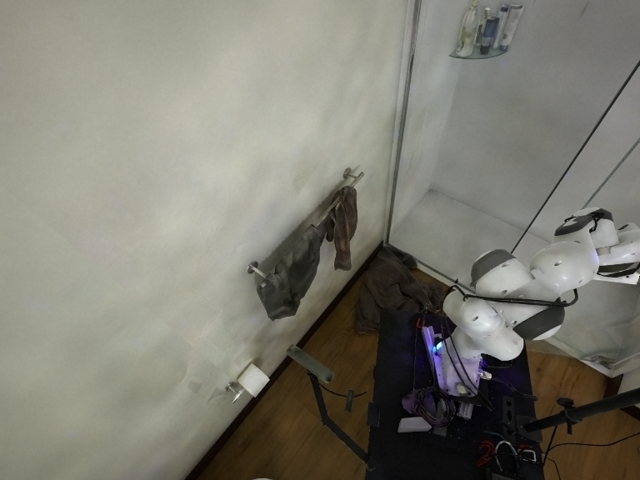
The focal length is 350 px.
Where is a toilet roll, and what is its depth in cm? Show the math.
Position in the image: (252, 375)
Endpoints: (244, 371), (262, 388)
Size in the image = √((262 - 244)² + (388 - 371)²) = 25 px
True size ≈ 11.8 cm
Depth = focal length × true size / size in the image = 350 × 11.8 / 25 = 165.2 cm
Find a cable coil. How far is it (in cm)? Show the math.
Position in the image: (445, 420)
Endpoints: (427, 421), (442, 390)
Size in the image = √((442 - 427)² + (421 - 390)²) = 34 px
True size ≈ 12.1 cm
Depth = focal length × true size / size in the image = 350 × 12.1 / 34 = 124.6 cm
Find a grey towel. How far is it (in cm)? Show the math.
Position in the image: (304, 257)
Endpoints: (265, 311), (319, 249)
Size in the image = √((319 - 265)² + (311 - 249)²) = 82 px
True size ≈ 33.3 cm
Depth = focal length × true size / size in the image = 350 × 33.3 / 82 = 142.1 cm
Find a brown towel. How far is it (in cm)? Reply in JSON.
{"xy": [342, 218], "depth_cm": 144.0}
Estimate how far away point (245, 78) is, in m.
0.860
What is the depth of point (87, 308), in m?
0.819
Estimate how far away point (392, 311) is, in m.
1.546
